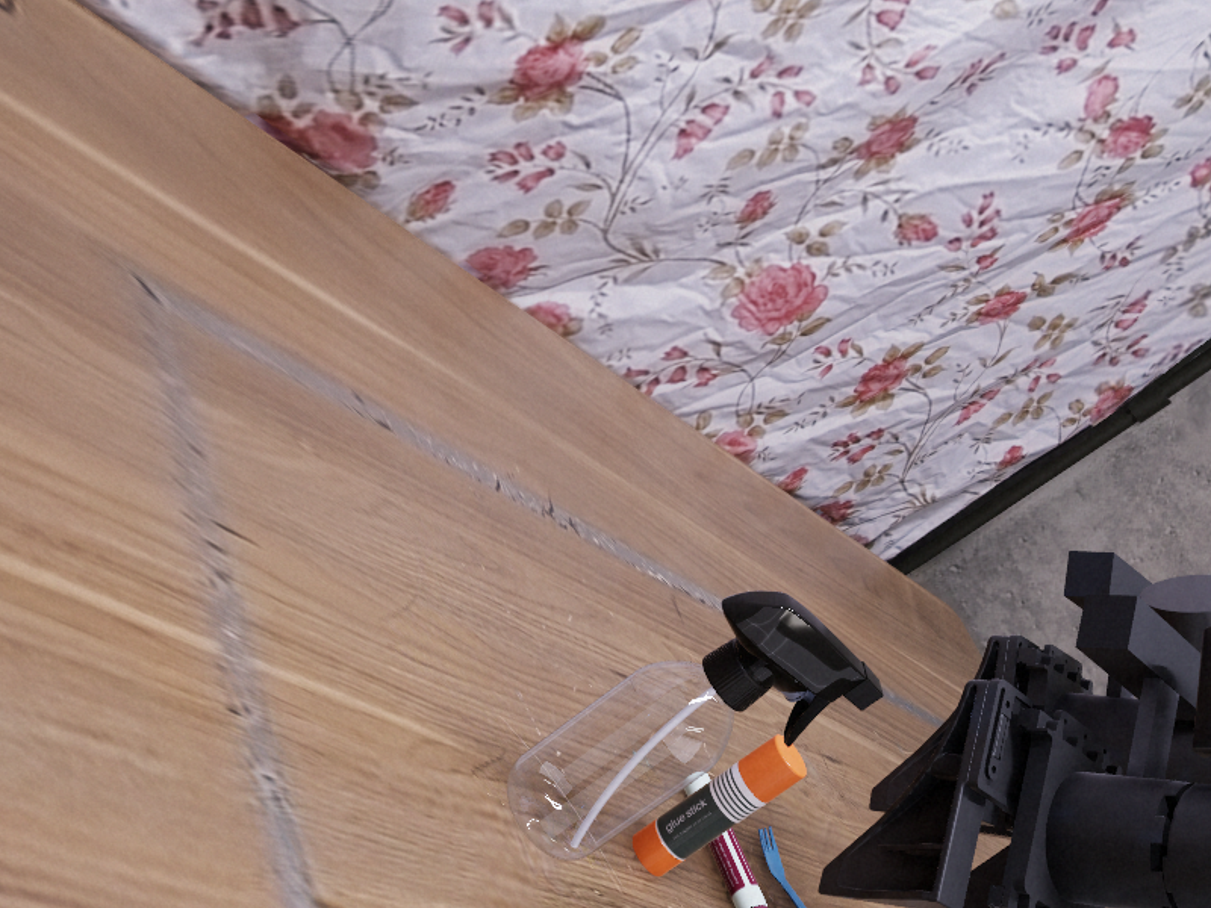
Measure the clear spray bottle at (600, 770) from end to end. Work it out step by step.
Actual size: about 11.8 cm
Edge pixels: (520, 827), (714, 691)
Size in the image = sqrt((714 - 520)^2 + (827 - 691)^2) = 237 px
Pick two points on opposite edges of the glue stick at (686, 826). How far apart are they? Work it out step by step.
Actual size: about 7.5 cm
Edge pixels: (638, 860), (746, 786)
Size in the image = sqrt((746 - 638)^2 + (860 - 786)^2) = 131 px
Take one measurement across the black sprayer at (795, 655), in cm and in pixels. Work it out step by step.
Actual size: about 5.8 cm
Edge pixels: (743, 711), (824, 625)
Size in the image = sqrt((824 - 743)^2 + (711 - 625)^2) = 118 px
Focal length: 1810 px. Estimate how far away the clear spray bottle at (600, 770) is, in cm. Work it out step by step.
Distance from the camera = focal length * actual size / size in the image = 1810 * 11.8 / 237 = 90.1 cm
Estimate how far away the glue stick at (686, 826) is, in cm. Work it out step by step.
Distance from the camera = focal length * actual size / size in the image = 1810 * 7.5 / 131 = 103.6 cm
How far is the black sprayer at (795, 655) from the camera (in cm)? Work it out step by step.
Distance from the camera = focal length * actual size / size in the image = 1810 * 5.8 / 118 = 89.0 cm
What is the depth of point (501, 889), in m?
0.853
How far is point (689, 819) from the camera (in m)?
0.979
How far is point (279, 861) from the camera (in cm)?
72.7
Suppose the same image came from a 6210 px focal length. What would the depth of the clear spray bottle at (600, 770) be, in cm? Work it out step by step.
Distance from the camera = focal length * actual size / size in the image = 6210 * 11.8 / 237 = 309.2 cm
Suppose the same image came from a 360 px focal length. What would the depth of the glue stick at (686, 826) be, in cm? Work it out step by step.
Distance from the camera = focal length * actual size / size in the image = 360 * 7.5 / 131 = 20.6 cm
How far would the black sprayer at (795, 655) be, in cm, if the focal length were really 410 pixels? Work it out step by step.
Distance from the camera = focal length * actual size / size in the image = 410 * 5.8 / 118 = 20.2 cm
